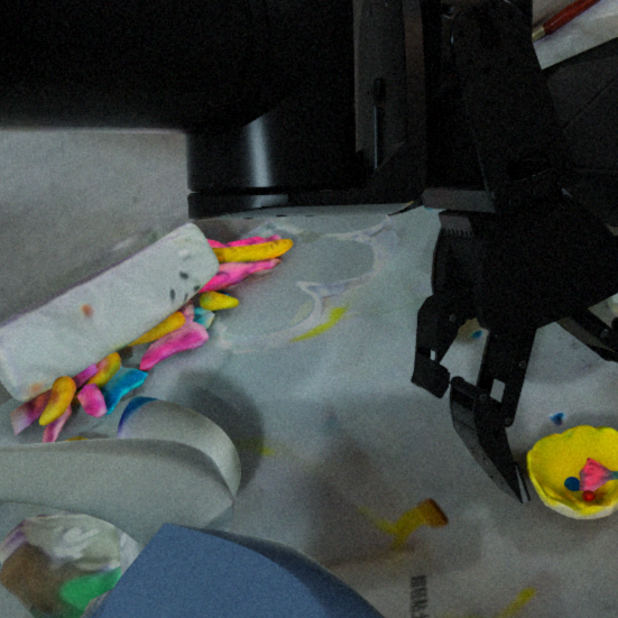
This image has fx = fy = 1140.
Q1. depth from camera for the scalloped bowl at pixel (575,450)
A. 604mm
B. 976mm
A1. A.

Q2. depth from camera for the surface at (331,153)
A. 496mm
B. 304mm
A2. A.

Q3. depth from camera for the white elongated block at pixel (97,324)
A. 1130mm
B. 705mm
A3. B.

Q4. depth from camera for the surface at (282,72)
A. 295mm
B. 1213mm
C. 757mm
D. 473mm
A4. D.

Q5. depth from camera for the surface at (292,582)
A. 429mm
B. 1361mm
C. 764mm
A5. A.

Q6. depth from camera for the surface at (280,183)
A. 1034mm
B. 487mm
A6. B.

